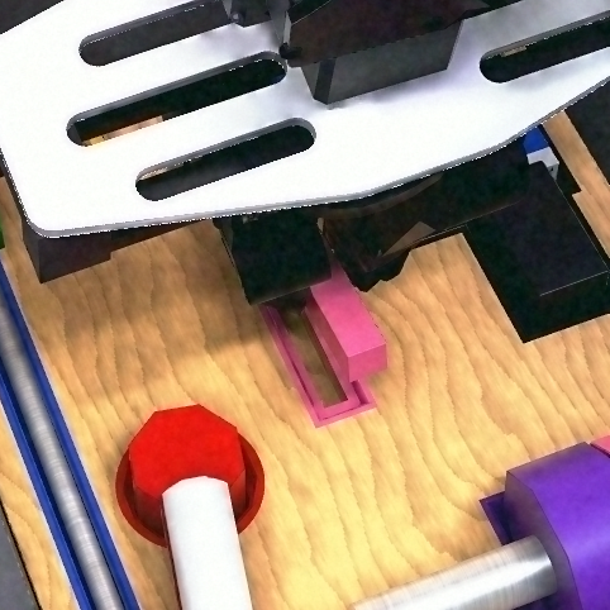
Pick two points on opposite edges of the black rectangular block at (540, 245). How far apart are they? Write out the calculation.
True size ≈ 2.2 cm
Opposite edges: (503, 268), (580, 222)
Size in the image = √((580 − 503)² + (268 − 222)²) = 90 px
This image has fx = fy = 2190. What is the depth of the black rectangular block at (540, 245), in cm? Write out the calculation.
Depth = focal length × true size / size in the image = 2190 × 2.2 / 90 = 53.5 cm
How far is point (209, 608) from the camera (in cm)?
47.9
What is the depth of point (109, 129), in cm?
43.9
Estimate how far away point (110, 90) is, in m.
0.419
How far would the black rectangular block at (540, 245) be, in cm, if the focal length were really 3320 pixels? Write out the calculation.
Depth = focal length × true size / size in the image = 3320 × 2.2 / 90 = 81.2 cm
